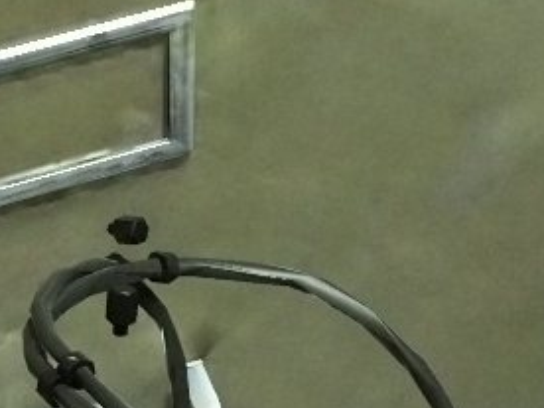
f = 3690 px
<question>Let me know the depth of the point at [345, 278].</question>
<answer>108.2cm</answer>
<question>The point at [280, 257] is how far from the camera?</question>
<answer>106.5cm</answer>
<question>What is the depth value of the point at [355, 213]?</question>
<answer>106.5cm</answer>
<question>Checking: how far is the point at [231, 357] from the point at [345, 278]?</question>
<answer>4.1cm</answer>
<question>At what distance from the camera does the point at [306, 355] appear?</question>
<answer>109.8cm</answer>
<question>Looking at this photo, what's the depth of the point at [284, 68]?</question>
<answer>101.5cm</answer>
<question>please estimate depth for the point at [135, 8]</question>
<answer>97.7cm</answer>
